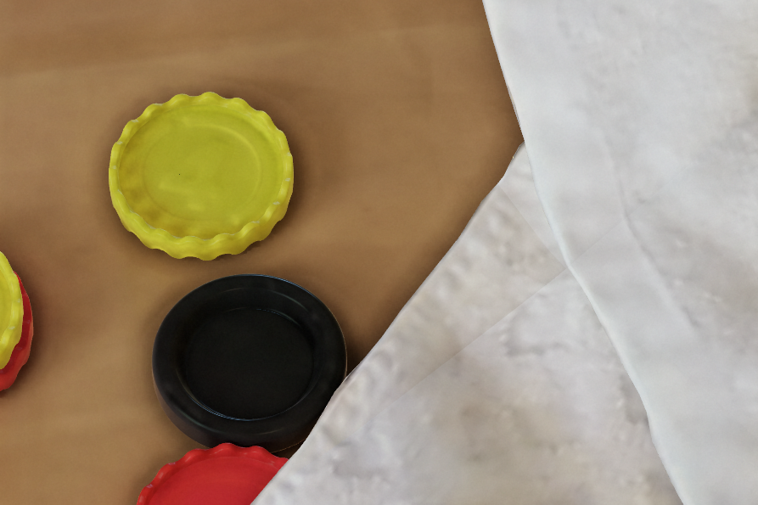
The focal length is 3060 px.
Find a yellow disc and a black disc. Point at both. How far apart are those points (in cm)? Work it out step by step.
Yellow disc: pixel (169, 166), depth ≈ 52.4 cm
Black disc: pixel (267, 358), depth ≈ 50.3 cm
Difference across the image ≈ 3.6 cm
Depth difference = 52.4 − 50.3 = 2.1 cm
Straight-line distance = √(difference across the image² + depth difference²) = √(3.6² + 2.1²) = 4.2 cm
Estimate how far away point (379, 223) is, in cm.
52.4
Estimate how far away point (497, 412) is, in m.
0.50
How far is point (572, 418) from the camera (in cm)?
49.8
